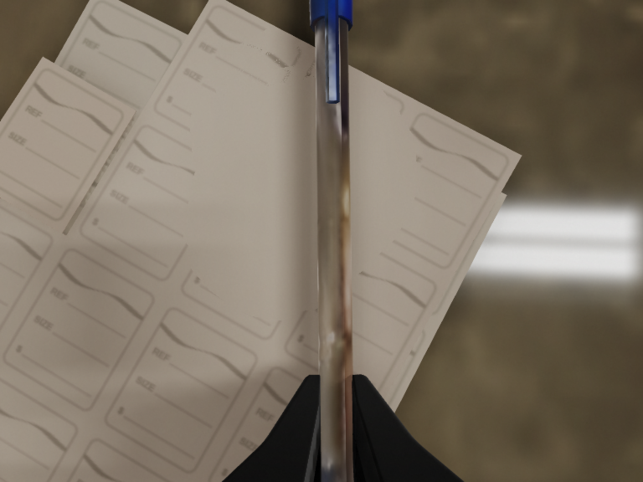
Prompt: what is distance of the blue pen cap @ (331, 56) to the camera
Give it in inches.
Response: 4.3 in

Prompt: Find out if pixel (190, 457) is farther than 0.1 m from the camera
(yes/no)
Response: Yes

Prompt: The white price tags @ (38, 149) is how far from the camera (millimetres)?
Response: 137 mm

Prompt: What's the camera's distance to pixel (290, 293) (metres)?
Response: 0.134 m

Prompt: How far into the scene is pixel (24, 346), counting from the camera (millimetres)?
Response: 134 mm

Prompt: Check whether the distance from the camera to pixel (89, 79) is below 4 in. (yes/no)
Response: No

